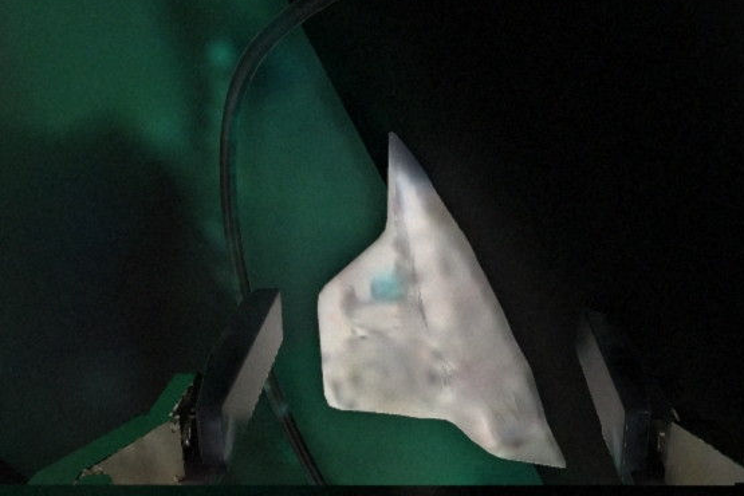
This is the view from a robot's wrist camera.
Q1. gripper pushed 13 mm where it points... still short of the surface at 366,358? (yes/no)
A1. Yes.

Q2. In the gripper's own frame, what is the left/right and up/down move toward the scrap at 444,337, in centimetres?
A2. Right by 0.4 cm, then down by 1.5 cm.

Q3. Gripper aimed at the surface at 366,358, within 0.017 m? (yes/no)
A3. No.

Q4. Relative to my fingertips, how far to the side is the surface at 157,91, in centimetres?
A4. Left by 8.6 cm.

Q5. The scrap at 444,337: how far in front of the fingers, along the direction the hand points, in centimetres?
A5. Approximately 1.6 cm.

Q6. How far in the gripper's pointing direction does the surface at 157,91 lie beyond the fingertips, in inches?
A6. Approximately 1.3 in.

